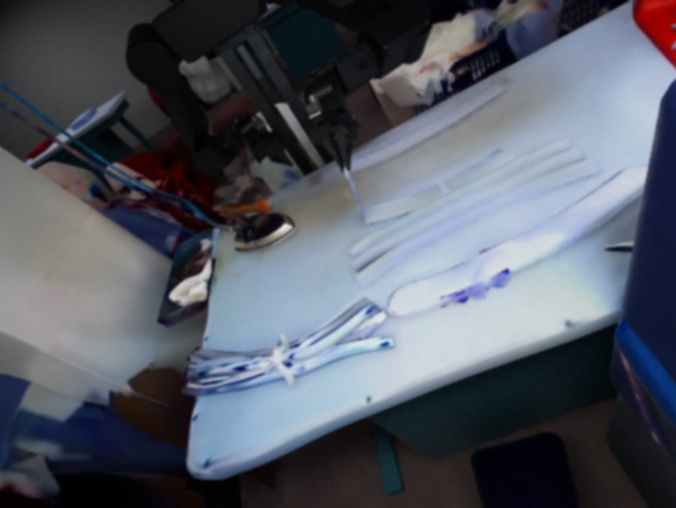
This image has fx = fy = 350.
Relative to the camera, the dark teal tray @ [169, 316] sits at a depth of 95 cm.
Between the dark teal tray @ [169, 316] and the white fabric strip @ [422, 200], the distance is 72 cm.
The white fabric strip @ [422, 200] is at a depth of 76 cm.
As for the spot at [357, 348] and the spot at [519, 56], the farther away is the spot at [519, 56].
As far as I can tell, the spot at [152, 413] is 118 cm from the camera.
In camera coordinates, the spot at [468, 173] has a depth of 74 cm.
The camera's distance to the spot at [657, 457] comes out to 59 cm.
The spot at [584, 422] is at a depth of 98 cm.
